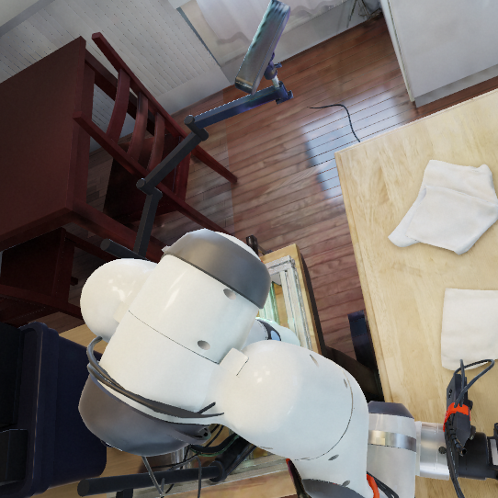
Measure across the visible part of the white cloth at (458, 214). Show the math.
Physical span: about 17.4 cm
Opposite edges: (419, 193), (486, 229)
Span in the image = sqrt((486 - 419)^2 + (229 - 193)^2) = 76 px
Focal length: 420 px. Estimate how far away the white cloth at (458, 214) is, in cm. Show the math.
Distance from the camera = focal length * physical span / span in the image = 420 * 17.4 / 76 = 96.2 cm
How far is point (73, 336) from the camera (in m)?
1.354
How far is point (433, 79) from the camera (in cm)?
194.7
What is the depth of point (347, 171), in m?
1.074
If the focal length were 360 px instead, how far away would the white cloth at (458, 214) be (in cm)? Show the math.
Distance from the camera = focal length * physical span / span in the image = 360 * 17.4 / 76 = 82.4 cm
